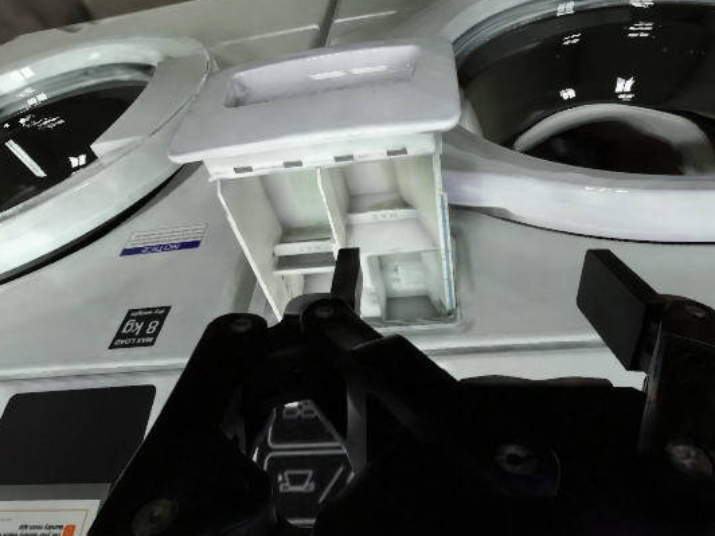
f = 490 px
- Does the gap between the lens and the spot at 325,362 exceed 9 in? Answer yes or no.
- No.
- Less than 20 in from the camera: is that where the spot at 458,112 is? Answer yes or no.
- Yes.
- Let me know whether the spot at 57,493 is farther from the camera than 20 in. Answer yes or no.
- No.
- Estimate the camera's range to the spot at 167,450. Answer in a sentence.
- The spot at 167,450 has a depth from the camera of 3.0 in.
- Guess how far the spot at 434,308 is from the lens. Answer in a sentence.
- The distance from the camera to the spot at 434,308 is 13.5 in.
- How far apart, point to point, are the spot at 511,386 and the spot at 434,308? Answer in a sentence.
- The straight-line distance between the spot at 511,386 and the spot at 434,308 is 9.8 in.
- Between the spot at 167,450 and the spot at 57,493, what's the distance? Answer in a sentence.
- The straight-line distance between the spot at 167,450 and the spot at 57,493 is 11.0 in.
- What's the camera depth reading for the spot at 511,386? Answer in a sentence.
- The depth of the spot at 511,386 is 3.7 in.
